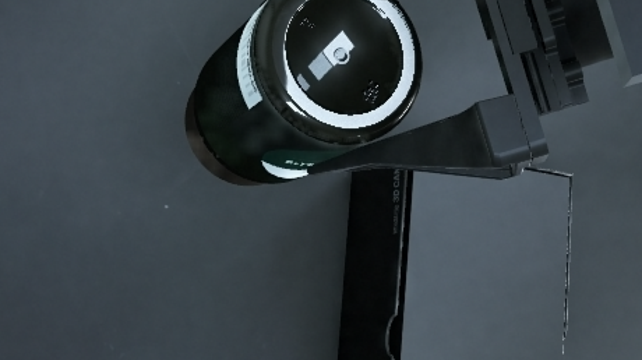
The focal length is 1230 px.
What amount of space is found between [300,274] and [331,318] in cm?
3.0

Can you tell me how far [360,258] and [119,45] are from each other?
0.175m

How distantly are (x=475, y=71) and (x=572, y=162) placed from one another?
0.084 meters

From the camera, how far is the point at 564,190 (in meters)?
0.664

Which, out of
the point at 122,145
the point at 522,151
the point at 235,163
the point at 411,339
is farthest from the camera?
the point at 122,145

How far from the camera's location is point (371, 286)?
65.0cm

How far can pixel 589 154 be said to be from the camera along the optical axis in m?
0.767

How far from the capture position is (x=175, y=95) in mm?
674

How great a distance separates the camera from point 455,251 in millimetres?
633

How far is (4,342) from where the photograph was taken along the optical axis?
2.028 feet

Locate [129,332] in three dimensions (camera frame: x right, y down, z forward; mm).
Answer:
(-100, 80, 642)

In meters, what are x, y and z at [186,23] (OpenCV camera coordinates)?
(-0.075, -0.087, 0.684)

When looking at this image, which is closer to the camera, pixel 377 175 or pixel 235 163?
pixel 235 163

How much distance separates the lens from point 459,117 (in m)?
0.394

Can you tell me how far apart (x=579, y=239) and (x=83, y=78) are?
1.033 ft

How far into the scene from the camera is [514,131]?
0.369 metres

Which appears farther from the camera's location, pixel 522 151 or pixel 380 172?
pixel 380 172

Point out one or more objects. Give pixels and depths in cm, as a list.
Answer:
- green bottle (356, 70): 43.5 cm
- black box (364, 237): 67.0 cm
